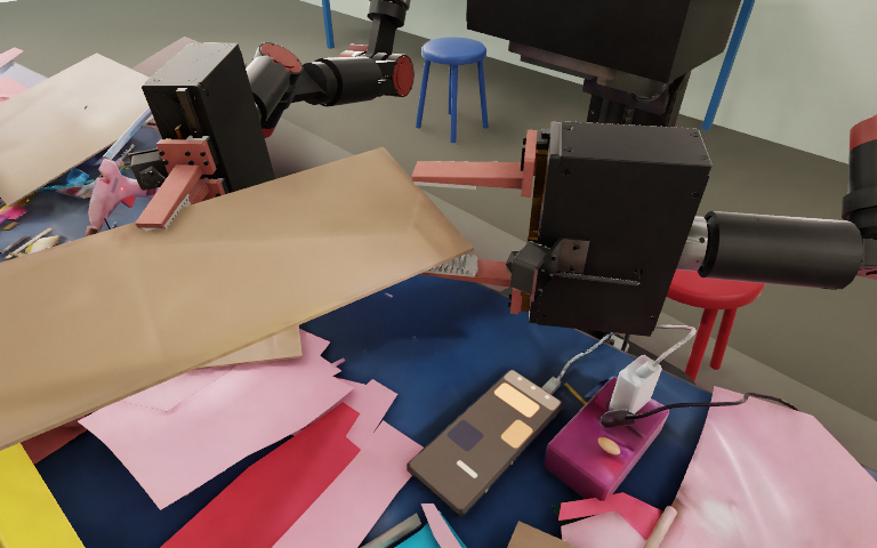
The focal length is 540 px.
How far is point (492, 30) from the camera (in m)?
0.714
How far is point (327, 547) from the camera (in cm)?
44.4
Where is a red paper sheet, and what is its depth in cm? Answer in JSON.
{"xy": [305, 467], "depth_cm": 50.0}
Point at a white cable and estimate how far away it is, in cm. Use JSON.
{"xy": [648, 368], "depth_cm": 46.5}
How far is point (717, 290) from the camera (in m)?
1.306
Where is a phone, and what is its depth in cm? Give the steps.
Pixel: (440, 470)
Edges: (461, 414), (512, 462)
Span in pixels = sqrt((512 - 461)^2 + (462 - 414)^2) = 70 px
Real span ≈ 6.8 cm
Distance from the camera = focal length * real span / span in pixels = 540 * 6.8 / 70 = 52.5 cm
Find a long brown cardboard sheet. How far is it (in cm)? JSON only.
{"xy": [65, 356], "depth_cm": 29.6}
